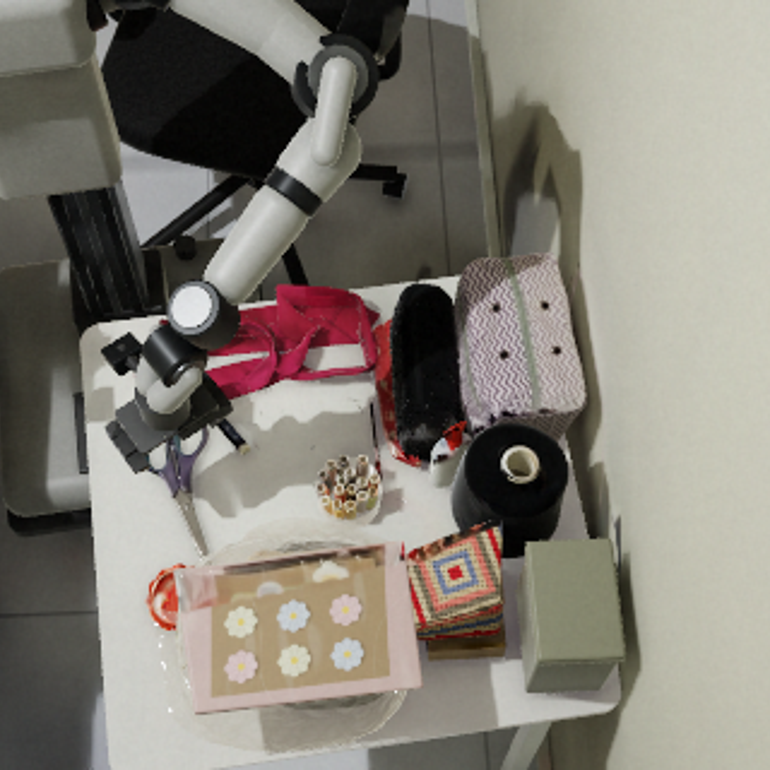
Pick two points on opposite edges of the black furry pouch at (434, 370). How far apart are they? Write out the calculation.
True span ≈ 8.3 cm
Edges: (392, 374), (459, 368)
Span in pixels = sqrt((459 - 392)^2 + (374 - 368)^2) = 67 px
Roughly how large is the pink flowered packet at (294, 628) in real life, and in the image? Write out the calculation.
True span ≈ 25.3 cm
Edges: (185, 642), (413, 614)
Span in pixels = sqrt((413 - 185)^2 + (642 - 614)^2) = 230 px
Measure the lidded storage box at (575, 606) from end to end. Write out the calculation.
True span ≈ 13.8 cm
Edges: (569, 539), (581, 663)
Span in pixels = sqrt((581 - 569)^2 + (663 - 539)^2) = 125 px
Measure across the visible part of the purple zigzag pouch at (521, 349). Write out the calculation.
True span ≈ 14.0 cm
Edges: (459, 355), (574, 345)
Span in pixels = sqrt((574 - 459)^2 + (355 - 345)^2) = 115 px
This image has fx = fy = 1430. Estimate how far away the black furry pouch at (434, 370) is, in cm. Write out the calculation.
Depth = focal length * true span / span in pixels = 1430 * 8.3 / 67 = 177.1 cm
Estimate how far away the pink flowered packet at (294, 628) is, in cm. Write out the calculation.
Depth = focal length * true span / span in pixels = 1430 * 25.3 / 230 = 157.3 cm
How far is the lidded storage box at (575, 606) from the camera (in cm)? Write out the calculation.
Depth = focal length * true span / span in pixels = 1430 * 13.8 / 125 = 157.9 cm
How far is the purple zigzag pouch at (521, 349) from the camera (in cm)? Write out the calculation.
Depth = focal length * true span / span in pixels = 1430 * 14.0 / 115 = 174.1 cm
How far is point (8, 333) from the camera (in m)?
2.497
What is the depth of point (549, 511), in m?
1.634
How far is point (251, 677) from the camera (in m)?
1.551
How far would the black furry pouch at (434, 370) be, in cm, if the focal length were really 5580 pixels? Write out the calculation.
Depth = focal length * true span / span in pixels = 5580 * 8.3 / 67 = 691.3 cm
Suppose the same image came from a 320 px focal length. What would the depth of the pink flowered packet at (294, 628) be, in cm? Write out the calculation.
Depth = focal length * true span / span in pixels = 320 * 25.3 / 230 = 35.2 cm
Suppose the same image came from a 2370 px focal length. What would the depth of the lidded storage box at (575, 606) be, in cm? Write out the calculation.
Depth = focal length * true span / span in pixels = 2370 * 13.8 / 125 = 261.6 cm
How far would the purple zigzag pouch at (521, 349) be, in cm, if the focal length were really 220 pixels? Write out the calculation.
Depth = focal length * true span / span in pixels = 220 * 14.0 / 115 = 26.8 cm
